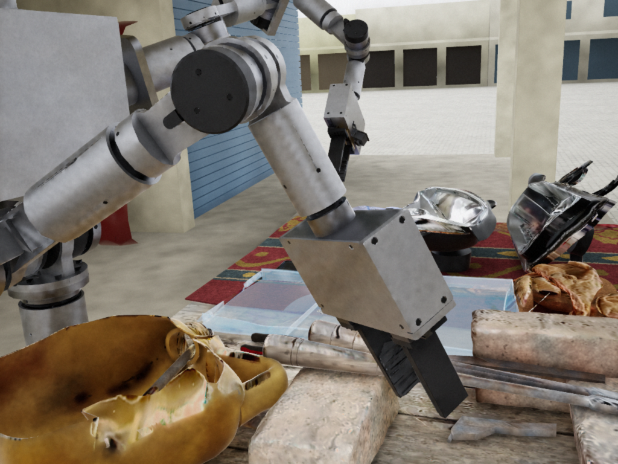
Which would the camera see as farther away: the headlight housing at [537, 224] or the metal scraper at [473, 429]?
Of the headlight housing at [537, 224] and the metal scraper at [473, 429], the more remote from the camera is the headlight housing.
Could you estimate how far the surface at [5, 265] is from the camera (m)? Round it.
The camera is separated from the surface at [5, 265] by 0.49 m.
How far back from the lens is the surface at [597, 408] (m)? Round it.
In this image, the depth of the surface at [597, 408] is roughly 0.58 m.
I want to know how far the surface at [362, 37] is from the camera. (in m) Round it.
The camera sees the surface at [362, 37] at a depth of 1.23 m.
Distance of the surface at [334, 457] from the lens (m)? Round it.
Along the camera's viewing axis, the surface at [334, 457] is 0.53 m out.
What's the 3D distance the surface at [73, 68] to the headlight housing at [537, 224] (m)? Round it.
The actual distance between the surface at [73, 68] and the headlight housing at [537, 224] is close to 0.92 m.
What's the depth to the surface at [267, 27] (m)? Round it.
The distance between the camera and the surface at [267, 27] comes out to 1.44 m.
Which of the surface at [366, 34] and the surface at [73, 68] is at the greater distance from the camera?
Of the two, the surface at [366, 34] and the surface at [73, 68], the farther is the surface at [366, 34].
